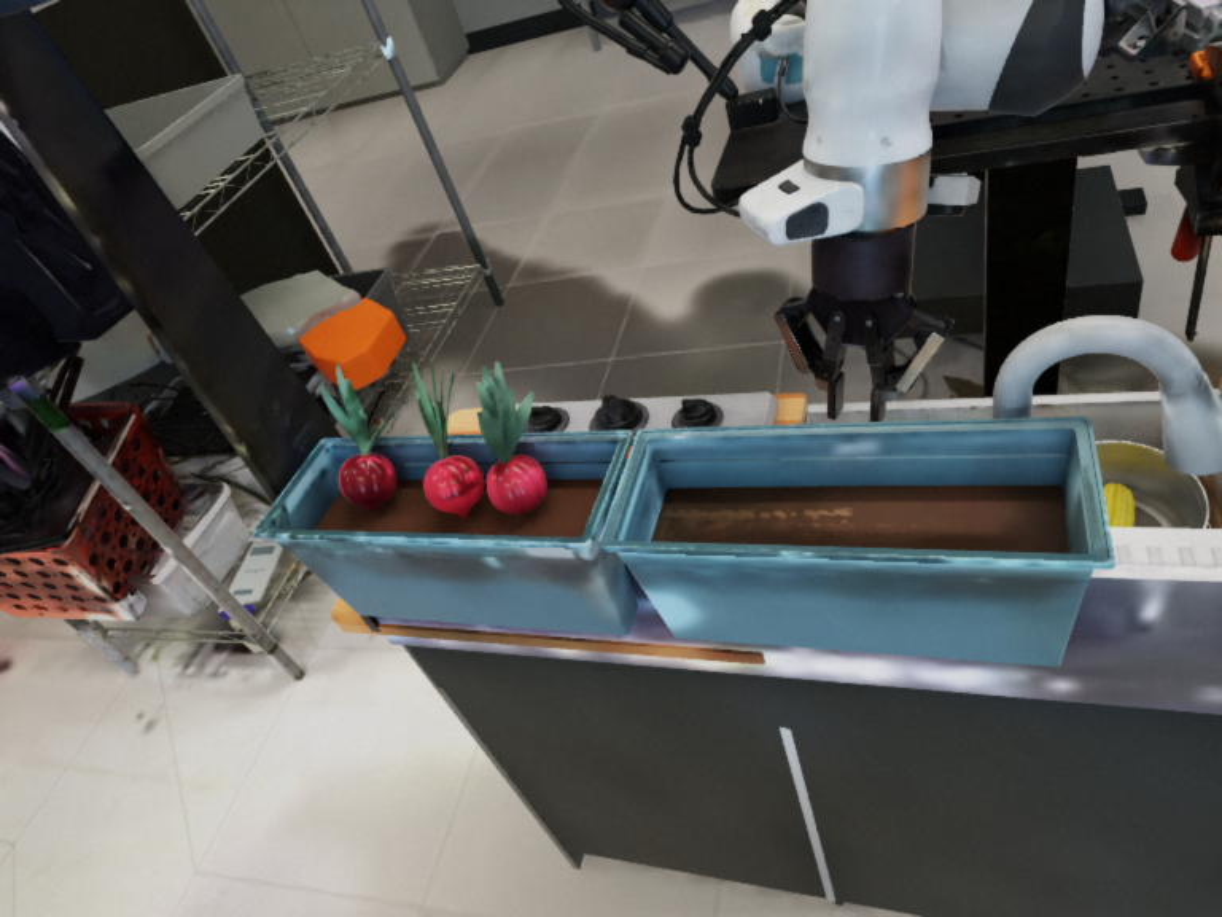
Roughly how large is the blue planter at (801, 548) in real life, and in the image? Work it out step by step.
Physical size ≈ 25.2 cm
Endpoints: (617, 553), (1112, 540)
Size in pixels = √((1112 − 617)² + (553 − 540)²) = 495 px
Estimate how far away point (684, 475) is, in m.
0.555
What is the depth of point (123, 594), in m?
1.410
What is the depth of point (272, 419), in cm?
61.9
